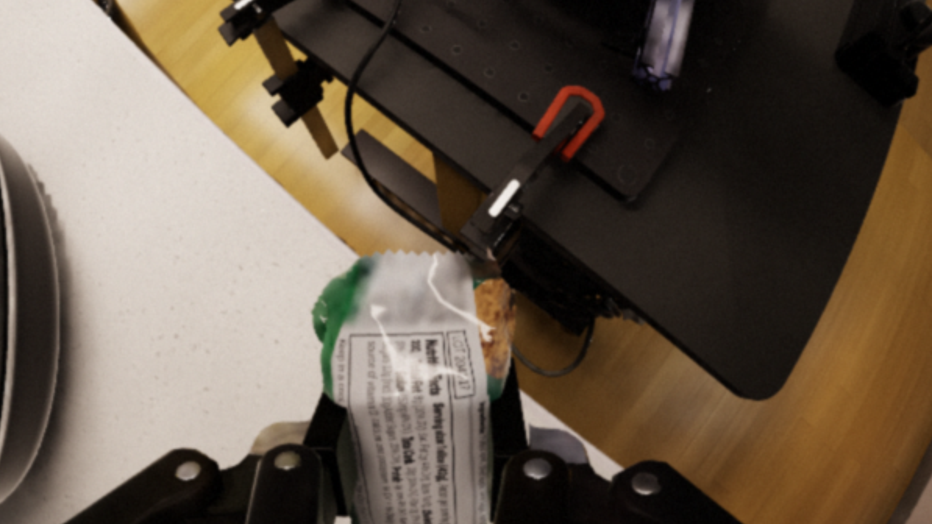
the frying pan at pixel (x=13, y=180) distance to camera:
0.208 m
the frying pan at pixel (x=13, y=180) side-to-side offset from the jaws:
left by 0.229 m
